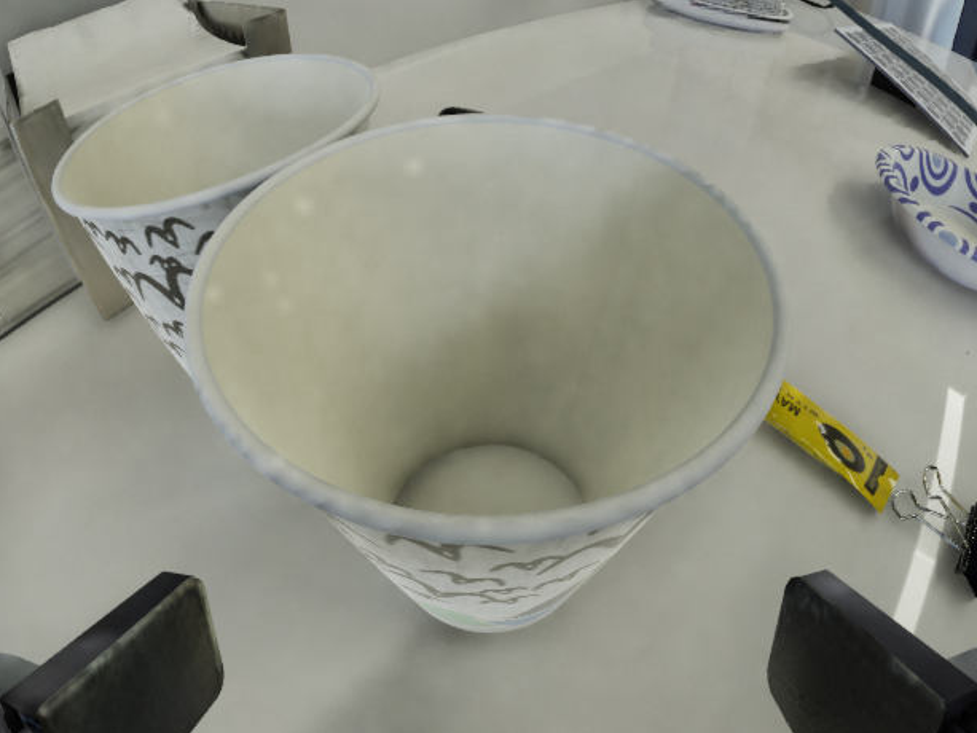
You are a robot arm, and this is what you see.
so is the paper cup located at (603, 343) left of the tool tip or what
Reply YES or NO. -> NO
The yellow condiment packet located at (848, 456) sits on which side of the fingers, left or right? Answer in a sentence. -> Relative to my fingers, the yellow condiment packet located at (848, 456) is on my right.
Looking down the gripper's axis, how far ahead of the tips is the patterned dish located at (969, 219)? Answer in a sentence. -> Moving straight along its axis, the tool tip reaches the level of the patterned dish located at (969, 219) after 20.9 centimeters.
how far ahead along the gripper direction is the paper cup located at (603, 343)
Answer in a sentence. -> The paper cup located at (603, 343) lies ahead of the gripper tips, along the gripper axis, by 4.9 centimeters.
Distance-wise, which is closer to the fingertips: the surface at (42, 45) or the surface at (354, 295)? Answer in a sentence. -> For the surface at (42, 45) versus the surface at (354, 295), the item nearer the tool tip is the surface at (354, 295).
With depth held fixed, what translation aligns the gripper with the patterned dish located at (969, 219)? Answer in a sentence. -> The alignment correction needed for the patterned dish located at (969, 219) in the gripper's own frame is 35.5 centimeters to the right and 11.9 centimeters up.
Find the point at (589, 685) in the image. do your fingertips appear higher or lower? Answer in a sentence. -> In the image, the fingertips appear higher than the point at (589, 685).
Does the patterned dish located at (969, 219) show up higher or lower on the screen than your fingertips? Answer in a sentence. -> In the picture, the patterned dish located at (969, 219) appears higher than the fingertips.
